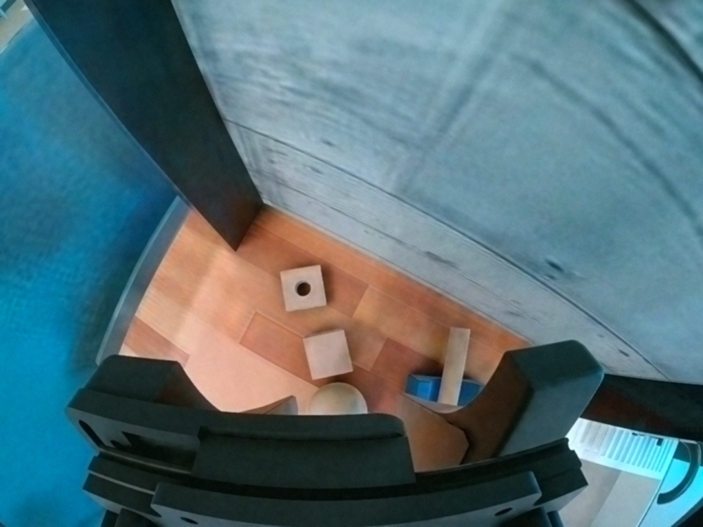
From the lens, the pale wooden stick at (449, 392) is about 20.8 centimetres away.
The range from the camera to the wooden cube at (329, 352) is 20.3 centimetres.
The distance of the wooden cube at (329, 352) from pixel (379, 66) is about 17.5 centimetres.
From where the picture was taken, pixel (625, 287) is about 8.8 centimetres away.
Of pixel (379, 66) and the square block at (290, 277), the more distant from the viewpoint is the square block at (290, 277).
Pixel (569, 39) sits 3.4 centimetres from the camera.
